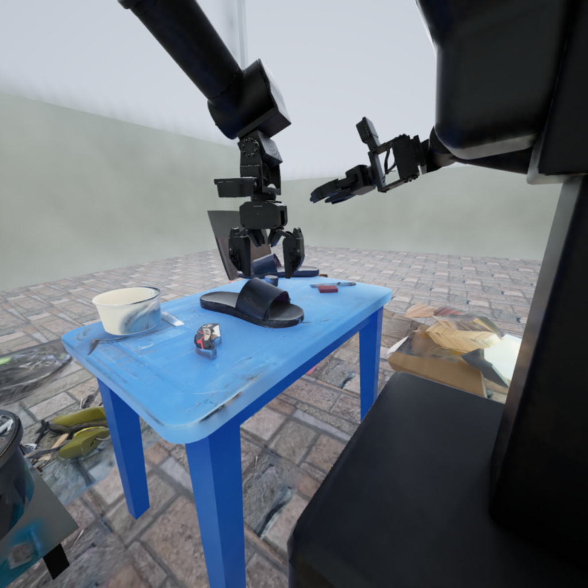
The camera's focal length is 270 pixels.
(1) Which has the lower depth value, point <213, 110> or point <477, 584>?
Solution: point <477, 584>
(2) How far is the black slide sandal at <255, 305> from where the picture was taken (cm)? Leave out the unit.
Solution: 54.7
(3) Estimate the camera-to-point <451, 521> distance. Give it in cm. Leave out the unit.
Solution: 42.2
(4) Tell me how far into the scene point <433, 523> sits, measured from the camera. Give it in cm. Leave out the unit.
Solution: 41.9
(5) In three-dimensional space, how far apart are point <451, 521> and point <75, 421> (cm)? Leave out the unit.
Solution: 115.5
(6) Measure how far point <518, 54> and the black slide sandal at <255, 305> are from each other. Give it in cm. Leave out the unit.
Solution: 48.6
